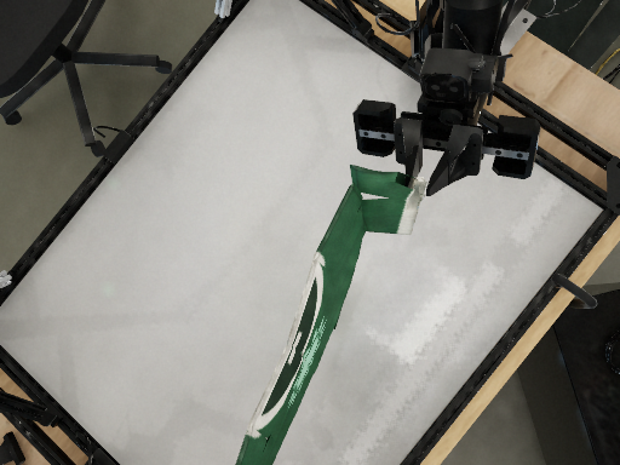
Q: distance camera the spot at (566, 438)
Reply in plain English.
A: About 1193 millimetres.
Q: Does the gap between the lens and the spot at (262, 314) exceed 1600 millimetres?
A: Nope.
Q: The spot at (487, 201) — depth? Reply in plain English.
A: 864 millimetres from the camera.
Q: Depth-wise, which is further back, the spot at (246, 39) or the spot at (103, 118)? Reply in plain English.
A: The spot at (103, 118) sits farther back.
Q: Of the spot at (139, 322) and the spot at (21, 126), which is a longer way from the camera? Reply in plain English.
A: It's the spot at (21, 126).
